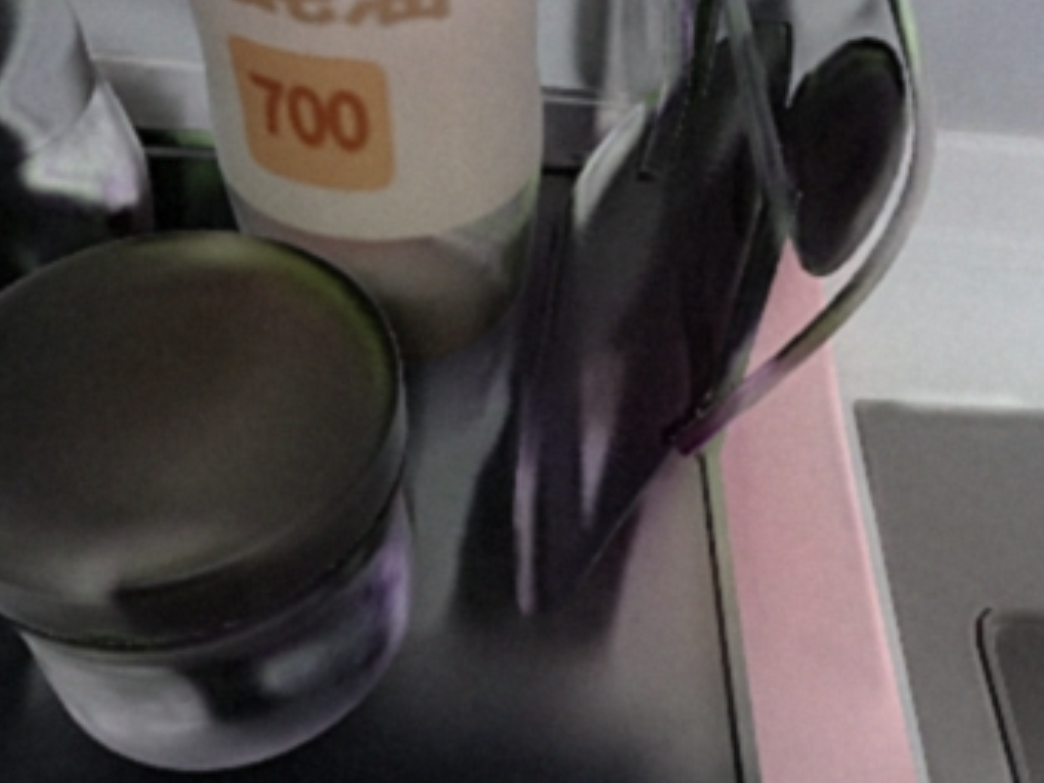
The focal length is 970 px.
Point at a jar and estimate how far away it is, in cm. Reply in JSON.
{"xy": [127, 397], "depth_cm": 15.4}
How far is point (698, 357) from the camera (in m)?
0.25
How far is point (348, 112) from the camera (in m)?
0.20
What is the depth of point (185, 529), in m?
0.14
